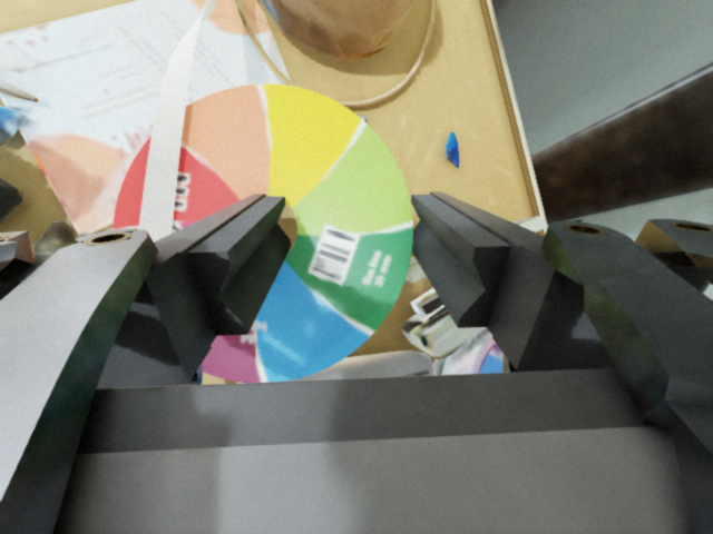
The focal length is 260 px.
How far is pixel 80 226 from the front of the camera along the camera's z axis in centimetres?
13.5

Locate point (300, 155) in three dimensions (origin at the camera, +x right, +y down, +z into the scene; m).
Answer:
(-0.022, -0.044, 0.101)

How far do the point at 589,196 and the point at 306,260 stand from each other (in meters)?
0.447

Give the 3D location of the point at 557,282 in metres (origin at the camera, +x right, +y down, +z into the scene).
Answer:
(0.033, 0.002, 0.042)

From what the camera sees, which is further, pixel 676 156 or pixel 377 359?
pixel 676 156

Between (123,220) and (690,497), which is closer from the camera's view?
(690,497)

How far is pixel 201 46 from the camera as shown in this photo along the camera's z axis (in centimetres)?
15.5

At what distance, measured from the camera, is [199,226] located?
0.205ft

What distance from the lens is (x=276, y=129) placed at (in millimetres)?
102

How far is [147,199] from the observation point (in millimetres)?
99

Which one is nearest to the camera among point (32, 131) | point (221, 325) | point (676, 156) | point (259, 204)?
point (221, 325)

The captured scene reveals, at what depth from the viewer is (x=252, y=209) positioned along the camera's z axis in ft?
0.265

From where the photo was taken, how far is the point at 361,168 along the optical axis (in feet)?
0.331

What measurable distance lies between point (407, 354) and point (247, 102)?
14.9 centimetres

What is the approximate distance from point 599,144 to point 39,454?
0.503 meters

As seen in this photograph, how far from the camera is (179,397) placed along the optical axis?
2.1 cm

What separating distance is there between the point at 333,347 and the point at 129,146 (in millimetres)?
160
